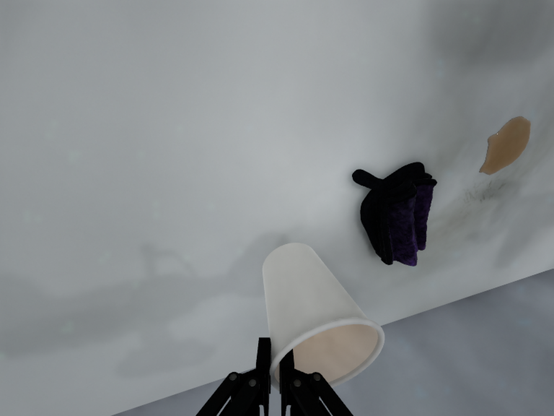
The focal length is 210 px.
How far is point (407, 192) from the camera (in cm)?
21.6
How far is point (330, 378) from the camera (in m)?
0.140
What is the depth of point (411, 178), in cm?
22.8
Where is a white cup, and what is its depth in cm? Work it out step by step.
Pixel: (296, 300)
Endpoints: (267, 318), (362, 311)
Span in the image = √((362 − 267)² + (318 − 311)²) = 95 px
Physical span ≈ 5.8 cm
Distance = focal length × physical span / span in the image = 210 × 5.8 / 95 = 12.8 cm
